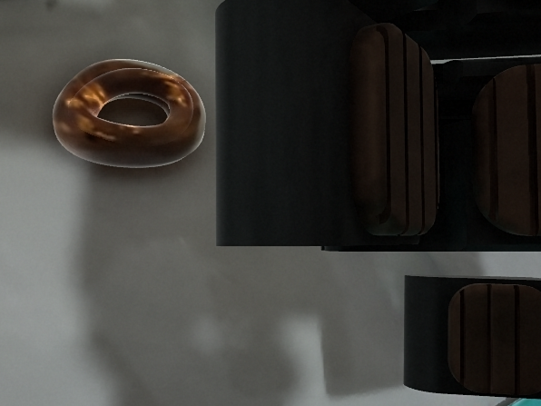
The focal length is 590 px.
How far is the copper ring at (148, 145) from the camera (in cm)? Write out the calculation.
Physical span ≈ 4.3 cm
Opposite edges: (52, 113), (205, 113)
Apparent span = 205 - 52 = 153 px
Distance from the camera = focal length * physical span / apparent span = 590 * 4.3 / 153 = 16.6 cm
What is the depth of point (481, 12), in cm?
6.1
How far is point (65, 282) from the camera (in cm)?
13.4
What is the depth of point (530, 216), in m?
0.06
